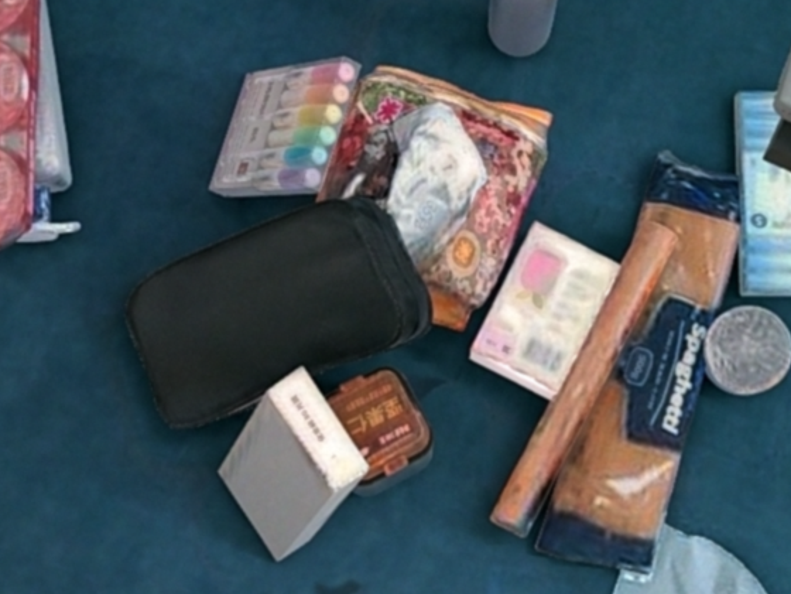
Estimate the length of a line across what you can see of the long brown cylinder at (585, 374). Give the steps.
Real size ≈ 23.2 cm
Opposite edges: (507, 529), (662, 224)
Size in pixels = √((662 − 507)² + (529 − 224)²) = 342 px
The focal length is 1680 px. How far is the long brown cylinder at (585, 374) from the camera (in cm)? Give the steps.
Depth = focal length × real size / size in pixels = 1680 × 23.2 / 342 = 114.0 cm
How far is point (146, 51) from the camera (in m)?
1.231
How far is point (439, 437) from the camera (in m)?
1.178
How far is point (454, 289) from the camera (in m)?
1.118
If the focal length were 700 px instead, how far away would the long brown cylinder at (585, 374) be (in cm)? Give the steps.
Depth = focal length × real size / size in pixels = 700 × 23.2 / 342 = 47.5 cm
